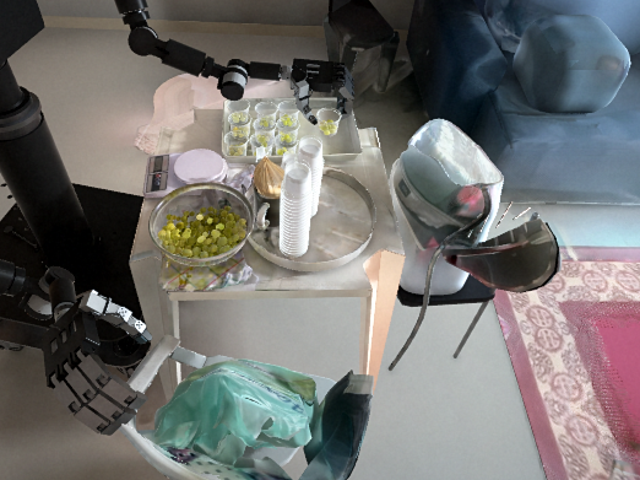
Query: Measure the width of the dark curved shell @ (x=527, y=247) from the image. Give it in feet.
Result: The dark curved shell @ (x=527, y=247): about 0.5 ft.
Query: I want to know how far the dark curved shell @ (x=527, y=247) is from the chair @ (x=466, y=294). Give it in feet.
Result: Estimated: 1.3 ft.
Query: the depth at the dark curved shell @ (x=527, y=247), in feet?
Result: It's roughly 4.0 ft from the lens.
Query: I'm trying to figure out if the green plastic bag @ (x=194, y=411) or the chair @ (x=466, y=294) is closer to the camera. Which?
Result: the green plastic bag
